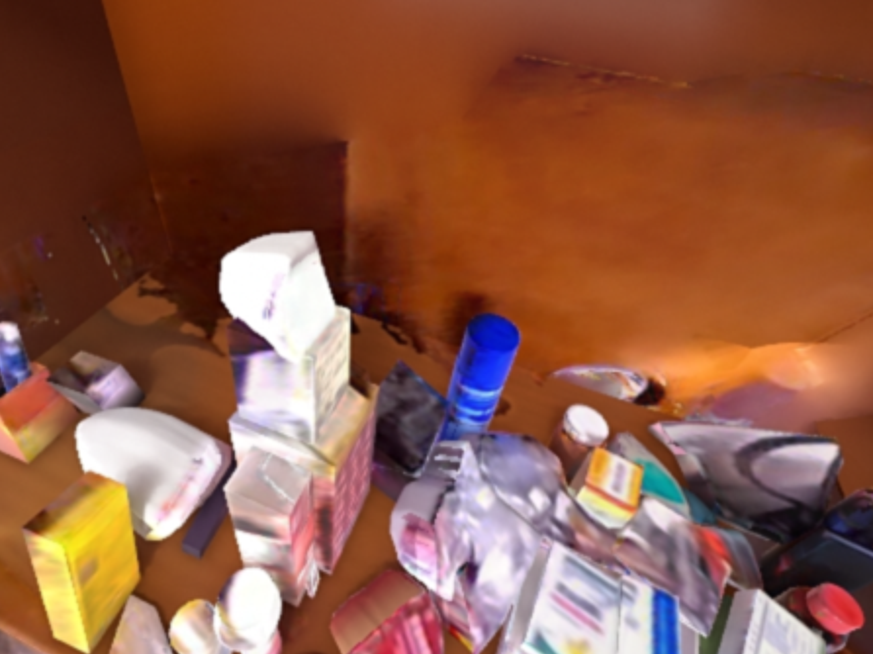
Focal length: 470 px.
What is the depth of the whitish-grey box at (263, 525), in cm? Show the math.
True size ≈ 5.9 cm
Opposite edges: (234, 527), (314, 524)
Size in the image = √((314 - 234)² + (527 - 524)²) = 80 px
Depth = focal length · true size / size in the image = 470 · 5.9 / 80 = 34.7 cm
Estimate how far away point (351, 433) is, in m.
0.338
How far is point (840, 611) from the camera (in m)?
0.359
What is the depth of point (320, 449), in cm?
32.5
